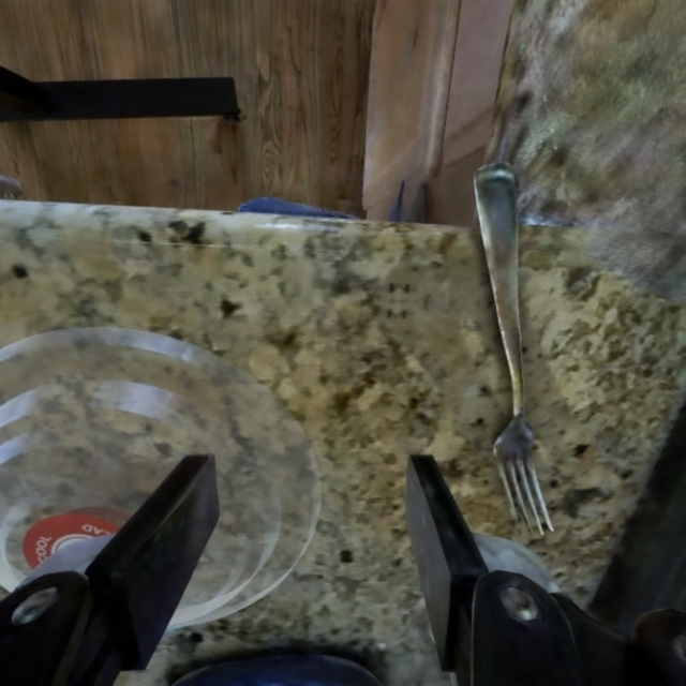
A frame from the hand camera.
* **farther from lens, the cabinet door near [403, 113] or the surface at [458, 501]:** the cabinet door near [403, 113]
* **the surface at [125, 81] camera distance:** 788 millimetres
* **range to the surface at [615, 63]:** 132 millimetres
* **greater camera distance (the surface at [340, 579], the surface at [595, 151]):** the surface at [340, 579]
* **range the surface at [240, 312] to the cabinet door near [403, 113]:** 471 millimetres
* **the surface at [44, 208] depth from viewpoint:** 143 millimetres
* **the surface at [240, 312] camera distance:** 158 millimetres
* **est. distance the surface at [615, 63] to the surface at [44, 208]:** 257 millimetres
